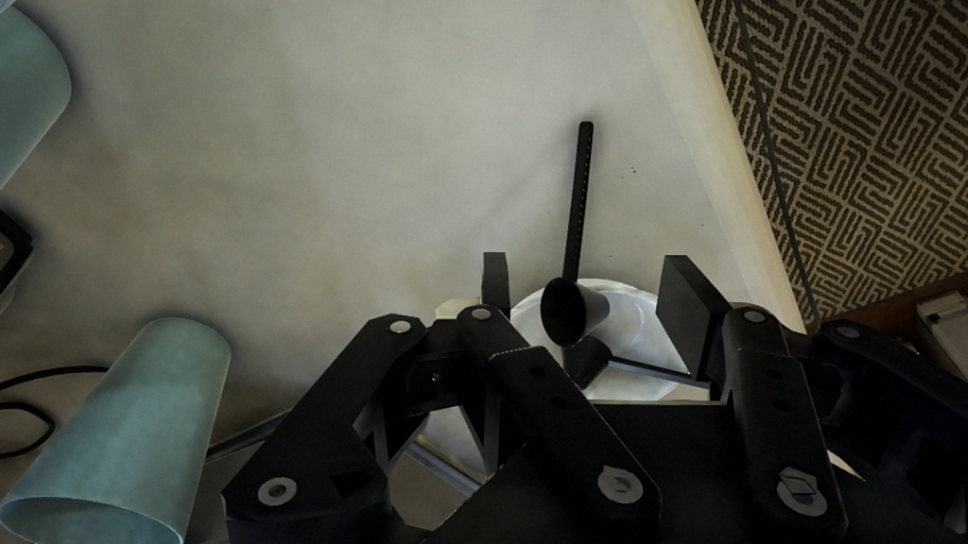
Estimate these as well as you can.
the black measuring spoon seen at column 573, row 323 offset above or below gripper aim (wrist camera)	down by 7.5 cm
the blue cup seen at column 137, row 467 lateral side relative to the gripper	left
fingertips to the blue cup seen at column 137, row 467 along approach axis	5.1 cm
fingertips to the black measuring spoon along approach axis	9.6 cm
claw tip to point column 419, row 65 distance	13.0 cm
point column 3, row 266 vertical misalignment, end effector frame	down by 4.7 cm
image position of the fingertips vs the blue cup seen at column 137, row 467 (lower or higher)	higher
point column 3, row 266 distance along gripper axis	10.9 cm
